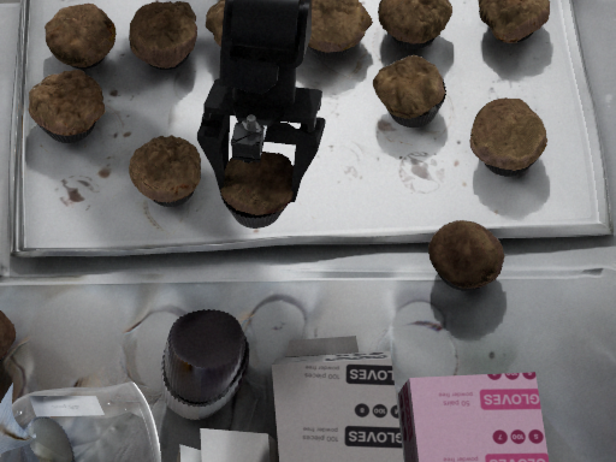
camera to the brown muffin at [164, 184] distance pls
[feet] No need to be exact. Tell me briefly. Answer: That's 5ft.
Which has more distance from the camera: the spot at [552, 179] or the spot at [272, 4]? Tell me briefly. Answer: I think the spot at [552, 179].
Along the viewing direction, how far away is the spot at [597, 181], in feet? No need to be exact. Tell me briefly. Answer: I'd say 5ft.
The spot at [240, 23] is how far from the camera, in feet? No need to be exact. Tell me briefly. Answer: About 5ft from the camera.
